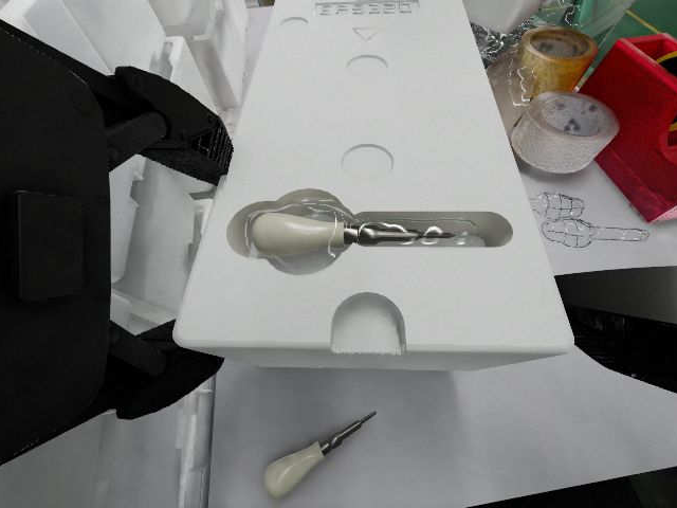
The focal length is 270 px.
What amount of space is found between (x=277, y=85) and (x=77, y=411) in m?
0.20

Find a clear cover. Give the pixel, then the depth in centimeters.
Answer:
[579, 232], 29.7 centimeters

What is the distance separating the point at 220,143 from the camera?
0.14 meters

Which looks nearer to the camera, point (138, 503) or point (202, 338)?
point (202, 338)

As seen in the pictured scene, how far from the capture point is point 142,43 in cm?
28.5

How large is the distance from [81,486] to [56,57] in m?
0.17

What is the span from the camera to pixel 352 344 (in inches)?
4.66

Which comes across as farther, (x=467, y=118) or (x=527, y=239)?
(x=467, y=118)

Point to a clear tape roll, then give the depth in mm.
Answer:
[577, 118], 343 mm

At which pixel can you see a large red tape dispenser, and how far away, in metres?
(651,93), 0.285 metres

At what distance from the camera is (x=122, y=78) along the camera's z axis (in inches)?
3.58

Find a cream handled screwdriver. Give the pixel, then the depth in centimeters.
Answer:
[277, 487], 20.4 centimeters

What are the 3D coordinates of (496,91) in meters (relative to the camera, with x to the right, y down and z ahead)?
(0.219, -0.223, 0.358)

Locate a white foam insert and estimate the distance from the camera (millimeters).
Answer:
[399, 270], 120 millimeters

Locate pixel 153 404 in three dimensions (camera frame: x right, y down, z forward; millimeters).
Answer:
(-69, 57, 105)

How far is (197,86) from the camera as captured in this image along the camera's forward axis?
0.37 m

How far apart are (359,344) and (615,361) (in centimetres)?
11.8

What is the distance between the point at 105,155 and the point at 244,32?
2.248 ft

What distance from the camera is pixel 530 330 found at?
0.10m

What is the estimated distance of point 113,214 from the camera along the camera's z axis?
19.3cm

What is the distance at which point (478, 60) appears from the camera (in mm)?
185

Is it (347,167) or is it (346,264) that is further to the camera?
(347,167)

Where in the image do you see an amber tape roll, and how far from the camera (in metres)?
[552, 62], 0.321 metres
